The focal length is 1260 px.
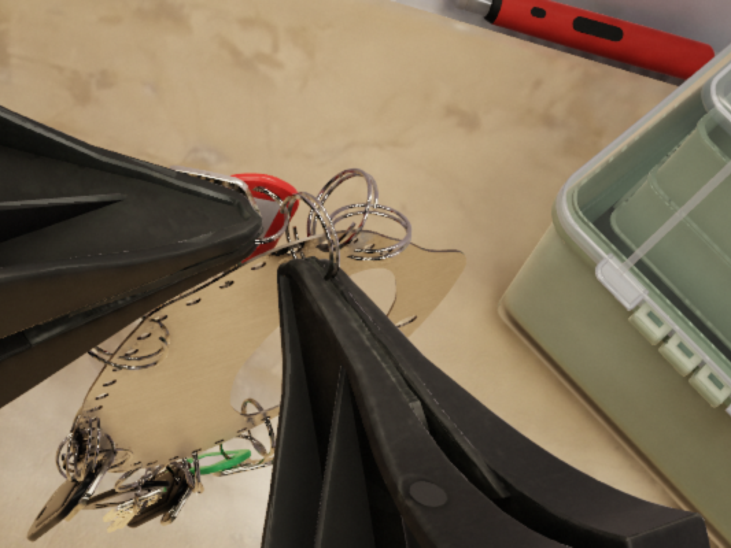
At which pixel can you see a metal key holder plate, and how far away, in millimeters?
(184,417), 408 millimeters

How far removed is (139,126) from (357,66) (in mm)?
138

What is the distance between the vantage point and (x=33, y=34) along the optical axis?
676 mm

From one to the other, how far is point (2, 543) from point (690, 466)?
0.334 meters

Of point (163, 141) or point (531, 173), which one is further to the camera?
point (531, 173)

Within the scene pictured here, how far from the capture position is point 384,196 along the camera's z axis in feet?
2.286

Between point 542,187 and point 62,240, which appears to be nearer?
point 62,240

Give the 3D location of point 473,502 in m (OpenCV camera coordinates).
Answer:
(0.022, 0.046, 0.256)

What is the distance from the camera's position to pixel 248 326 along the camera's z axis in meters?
0.352

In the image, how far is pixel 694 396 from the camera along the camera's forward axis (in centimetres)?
60.3

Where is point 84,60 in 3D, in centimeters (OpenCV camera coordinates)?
(-15.1, -11.4, 67.8)

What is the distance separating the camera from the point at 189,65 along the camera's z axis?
0.697 meters

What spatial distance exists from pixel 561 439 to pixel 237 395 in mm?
173

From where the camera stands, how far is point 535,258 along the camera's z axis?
631 mm

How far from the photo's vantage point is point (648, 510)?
0.833 ft

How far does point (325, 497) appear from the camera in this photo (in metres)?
0.290

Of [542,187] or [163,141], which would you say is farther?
[542,187]

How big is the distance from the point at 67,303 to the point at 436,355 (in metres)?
0.404
